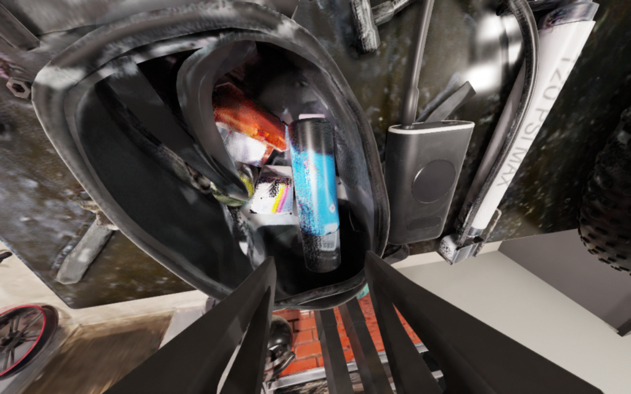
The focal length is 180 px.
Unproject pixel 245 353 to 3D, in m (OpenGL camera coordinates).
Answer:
(-0.029, -0.065, -0.077)

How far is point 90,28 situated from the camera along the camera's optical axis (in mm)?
71

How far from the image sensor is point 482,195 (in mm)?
217

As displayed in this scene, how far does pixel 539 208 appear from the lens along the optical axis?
305 millimetres

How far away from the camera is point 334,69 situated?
0.086 m

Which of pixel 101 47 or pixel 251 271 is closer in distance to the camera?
pixel 101 47

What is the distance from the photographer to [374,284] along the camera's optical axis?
93 millimetres

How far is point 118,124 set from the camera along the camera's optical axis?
9.9 centimetres

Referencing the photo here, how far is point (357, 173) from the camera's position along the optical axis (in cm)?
15.0

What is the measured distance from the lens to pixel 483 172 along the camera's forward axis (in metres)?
0.221

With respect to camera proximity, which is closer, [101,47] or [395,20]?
[101,47]

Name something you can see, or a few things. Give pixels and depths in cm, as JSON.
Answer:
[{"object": "blue spray can", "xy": [318, 139], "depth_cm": 13.2}, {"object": "wrench", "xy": [68, 274], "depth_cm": 20.2}, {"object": "small hexagonal ring", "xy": [23, 85], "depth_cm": 13.0}, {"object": "black electric pump", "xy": [423, 207], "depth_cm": 20.1}, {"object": "orange white container", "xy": [246, 146], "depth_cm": 14.3}, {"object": "white hand pump", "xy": [550, 67], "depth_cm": 16.2}]

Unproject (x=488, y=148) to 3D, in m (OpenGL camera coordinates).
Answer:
(0.203, 0.058, -0.216)

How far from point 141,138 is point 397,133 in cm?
19.6

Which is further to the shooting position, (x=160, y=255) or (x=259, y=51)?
(x=259, y=51)

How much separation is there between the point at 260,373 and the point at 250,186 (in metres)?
0.112

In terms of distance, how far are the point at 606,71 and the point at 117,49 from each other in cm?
45.0

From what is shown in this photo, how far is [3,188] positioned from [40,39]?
205mm
